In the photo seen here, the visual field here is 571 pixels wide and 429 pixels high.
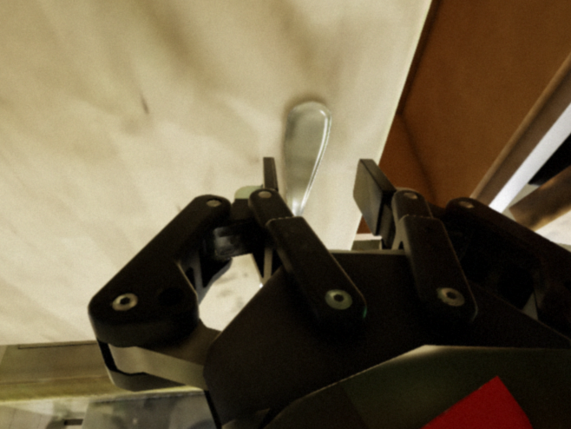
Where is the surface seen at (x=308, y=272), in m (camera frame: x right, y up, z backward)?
(0.005, -0.014, -0.082)

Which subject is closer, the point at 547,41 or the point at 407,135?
the point at 547,41

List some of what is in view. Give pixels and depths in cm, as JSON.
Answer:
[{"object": "silver spoon", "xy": [313, 141], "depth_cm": 17.0}]

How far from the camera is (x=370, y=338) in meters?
0.074

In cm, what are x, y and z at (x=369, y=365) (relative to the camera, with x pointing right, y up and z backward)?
(1.7, -3.0, -6.8)

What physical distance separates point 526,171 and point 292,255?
0.816ft

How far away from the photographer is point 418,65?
0.396 meters

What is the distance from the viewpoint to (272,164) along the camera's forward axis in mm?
153

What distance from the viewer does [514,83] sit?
0.245 m

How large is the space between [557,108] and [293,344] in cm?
24.3

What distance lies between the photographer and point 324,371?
66 mm

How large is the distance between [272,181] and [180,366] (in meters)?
0.081

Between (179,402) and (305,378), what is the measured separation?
0.858 m

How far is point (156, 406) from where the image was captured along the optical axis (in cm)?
77.8

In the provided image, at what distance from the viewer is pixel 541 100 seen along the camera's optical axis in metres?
0.225

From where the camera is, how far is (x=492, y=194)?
11.19 inches

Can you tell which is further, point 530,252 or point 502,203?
point 502,203
